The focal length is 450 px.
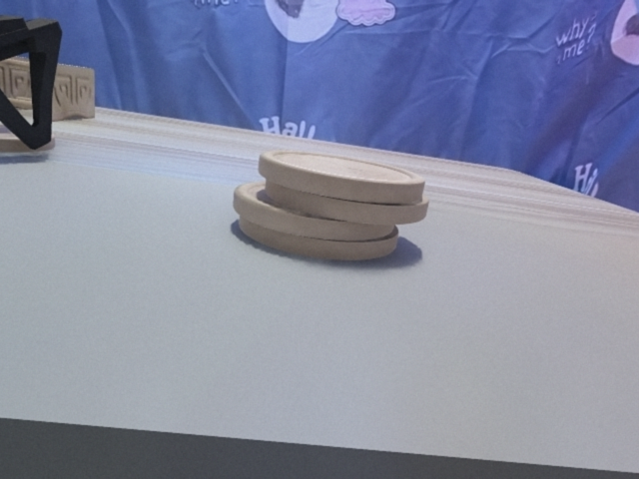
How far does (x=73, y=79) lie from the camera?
0.520 meters

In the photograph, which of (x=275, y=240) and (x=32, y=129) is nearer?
(x=275, y=240)

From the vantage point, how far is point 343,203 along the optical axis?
18.0 centimetres

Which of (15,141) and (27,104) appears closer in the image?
(15,141)

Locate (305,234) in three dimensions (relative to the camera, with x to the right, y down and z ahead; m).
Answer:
(-0.006, -0.002, 0.184)

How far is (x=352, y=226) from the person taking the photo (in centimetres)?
18.6

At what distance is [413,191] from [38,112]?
0.256m

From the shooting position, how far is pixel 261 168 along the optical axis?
20.0 centimetres

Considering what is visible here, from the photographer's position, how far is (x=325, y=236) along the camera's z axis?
184mm

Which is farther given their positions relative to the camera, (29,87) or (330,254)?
(29,87)

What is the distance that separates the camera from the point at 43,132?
0.307 m

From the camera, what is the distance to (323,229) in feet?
0.601

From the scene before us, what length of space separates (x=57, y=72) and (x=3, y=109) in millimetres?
247

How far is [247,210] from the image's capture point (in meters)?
0.194

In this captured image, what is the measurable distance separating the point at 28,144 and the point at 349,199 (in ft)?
0.793

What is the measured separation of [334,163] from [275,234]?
55 millimetres

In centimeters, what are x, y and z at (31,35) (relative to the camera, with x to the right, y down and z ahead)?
(-16.7, -11.9, 26.7)
